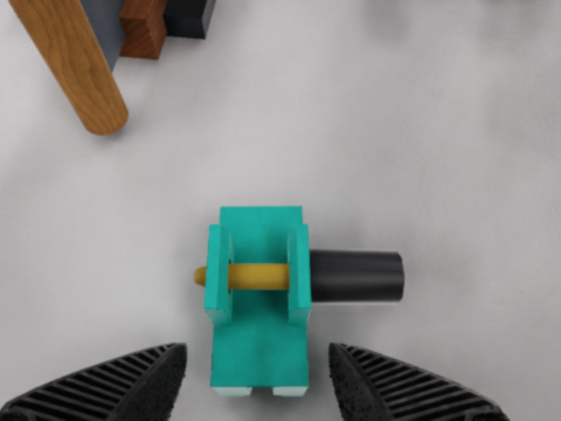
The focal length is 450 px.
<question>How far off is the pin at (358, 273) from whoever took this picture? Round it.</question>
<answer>It's roughly 5 inches from the lens.</answer>
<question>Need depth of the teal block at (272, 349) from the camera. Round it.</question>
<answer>It's about 6 inches away.</answer>
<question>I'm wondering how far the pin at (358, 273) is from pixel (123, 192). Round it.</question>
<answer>That's roughly 5 inches.</answer>
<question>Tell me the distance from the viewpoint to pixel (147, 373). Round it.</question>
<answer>Roughly 4 inches.</answer>
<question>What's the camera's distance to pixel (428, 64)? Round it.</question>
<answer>I'd estimate 10 inches.</answer>
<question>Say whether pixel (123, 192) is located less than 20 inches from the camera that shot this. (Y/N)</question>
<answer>Y</answer>
